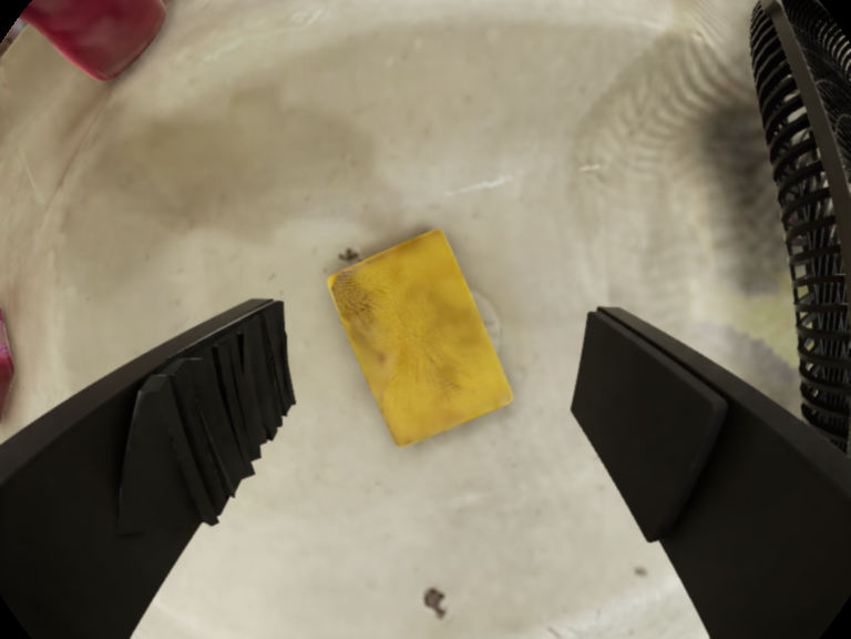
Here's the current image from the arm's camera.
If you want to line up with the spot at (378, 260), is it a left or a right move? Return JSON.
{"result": "left"}
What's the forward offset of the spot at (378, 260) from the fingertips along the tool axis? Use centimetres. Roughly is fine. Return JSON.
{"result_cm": 12}
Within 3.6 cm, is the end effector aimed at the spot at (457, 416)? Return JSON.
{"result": false}
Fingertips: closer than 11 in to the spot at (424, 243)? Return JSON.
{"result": true}
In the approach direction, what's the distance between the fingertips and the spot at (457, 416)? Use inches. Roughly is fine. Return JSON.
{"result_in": 4}
